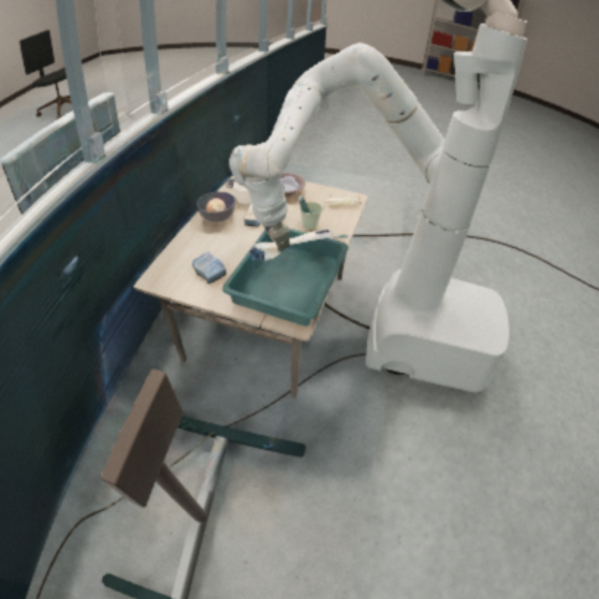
**Question:** What distance separates the spot at (458,80) from the camera? Tell me briefly.
**Answer:** From the lens, the spot at (458,80) is about 0.808 m away.

**Question:** What is the depth value of the spot at (306,115)? Tell me briefly.
**Answer:** The depth of the spot at (306,115) is 0.898 m.

**Question:** How far does the spot at (458,93) lie from the point of view of this shot? Tell me briefly.
**Answer:** From the viewpoint of this photo, the spot at (458,93) is 0.835 m away.

**Question:** How far into the scene is the spot at (489,154), counting from the camera? Tell me briefly.
**Answer:** The distance from the camera to the spot at (489,154) is 0.890 m.

**Question:** What distance is there between the spot at (486,165) and the spot at (498,124)? Tell me briefly.
**Answer:** Measured point to point, the spot at (486,165) and the spot at (498,124) are 0.122 m apart.

**Question:** What is the distance between the camera and the spot at (486,165)? Tell me briefly.
**Answer:** From where the picture was taken, the spot at (486,165) is about 0.913 m away.

**Question:** Work out how much farther the spot at (449,356) lies from the camera than the spot at (498,124) does. Tell me briefly.
**Answer:** The extra depth of the spot at (449,356) over the spot at (498,124) is 0.474 m.

**Question:** Please estimate how far the spot at (489,154) lies from the spot at (458,80). Tell me briefly.
**Answer:** The spot at (489,154) and the spot at (458,80) are 0.211 m apart.

